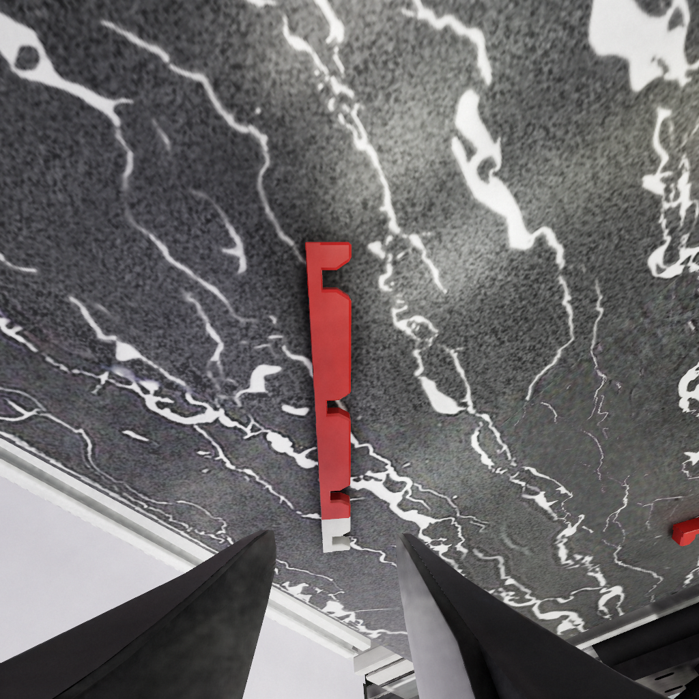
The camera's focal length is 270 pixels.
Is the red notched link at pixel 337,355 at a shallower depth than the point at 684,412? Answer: Yes.
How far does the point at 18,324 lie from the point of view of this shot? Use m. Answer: Roughly 0.095 m.
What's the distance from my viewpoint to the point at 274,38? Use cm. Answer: Roughly 7.1 cm.
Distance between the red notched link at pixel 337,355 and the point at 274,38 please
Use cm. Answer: Roughly 9.2 cm.
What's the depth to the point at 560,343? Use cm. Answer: Roughly 11.5 cm.
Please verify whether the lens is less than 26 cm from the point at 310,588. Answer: Yes.
